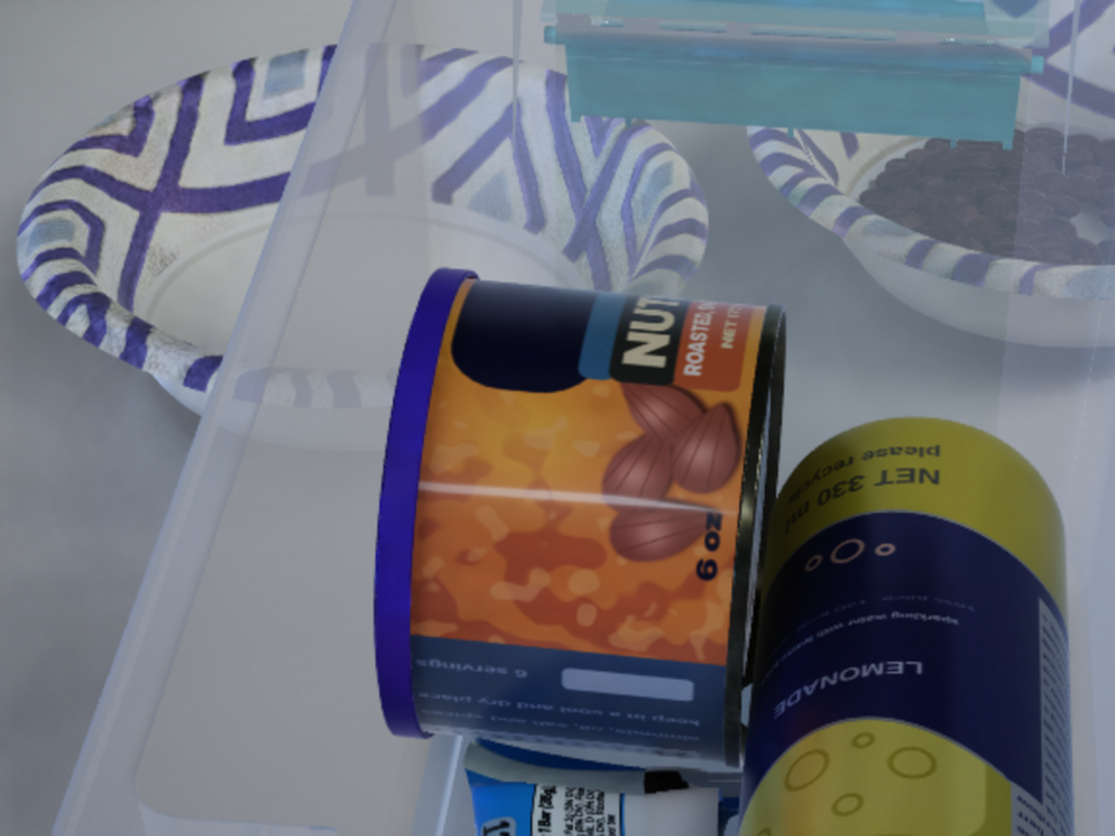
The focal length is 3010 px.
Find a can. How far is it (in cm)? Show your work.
Pixel: (649, 641)
Edge pixels: (567, 746), (620, 292)
Size in pixels = √((620 - 567)² + (746 - 292)²) = 457 px
Physical size ≈ 8.1 cm
Depth = focal length × physical size / size in pixels = 3010 × 8.1 / 457 = 53.4 cm
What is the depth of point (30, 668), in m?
0.585
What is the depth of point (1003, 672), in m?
0.504
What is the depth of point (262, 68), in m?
0.710
